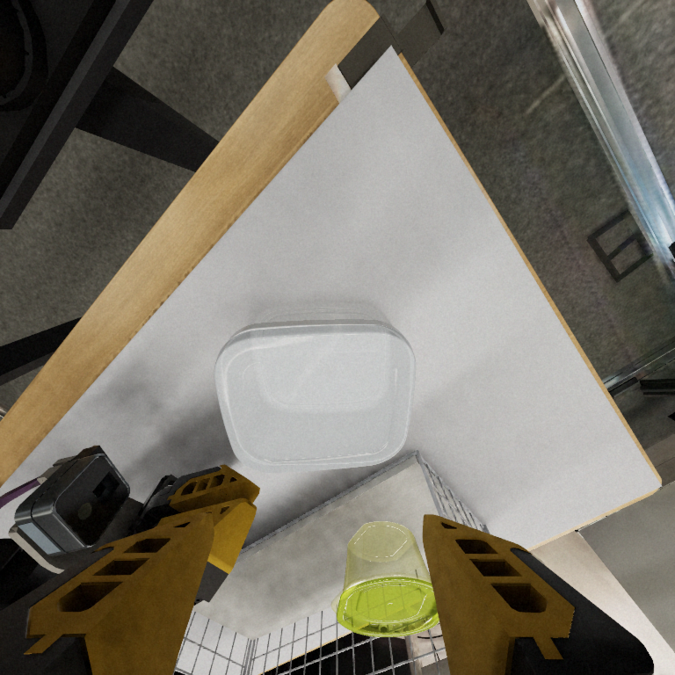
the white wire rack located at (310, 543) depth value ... 31.4 centimeters
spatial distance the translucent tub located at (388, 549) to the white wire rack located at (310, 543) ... 9.7 centimeters
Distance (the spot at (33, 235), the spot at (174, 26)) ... 67.7 centimeters
